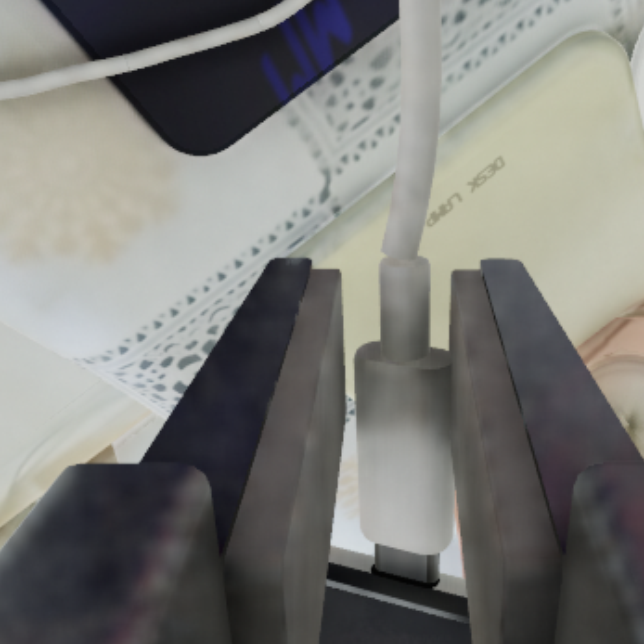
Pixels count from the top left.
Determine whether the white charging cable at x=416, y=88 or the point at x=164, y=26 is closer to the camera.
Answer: The white charging cable at x=416, y=88
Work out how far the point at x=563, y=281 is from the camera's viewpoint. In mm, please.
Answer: 325 mm
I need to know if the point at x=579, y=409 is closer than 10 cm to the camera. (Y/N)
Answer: Y
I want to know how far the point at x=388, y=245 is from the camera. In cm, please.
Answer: 7.8 cm
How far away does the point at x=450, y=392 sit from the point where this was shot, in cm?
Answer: 8.1 cm
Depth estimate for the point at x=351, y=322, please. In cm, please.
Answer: 29.1 cm
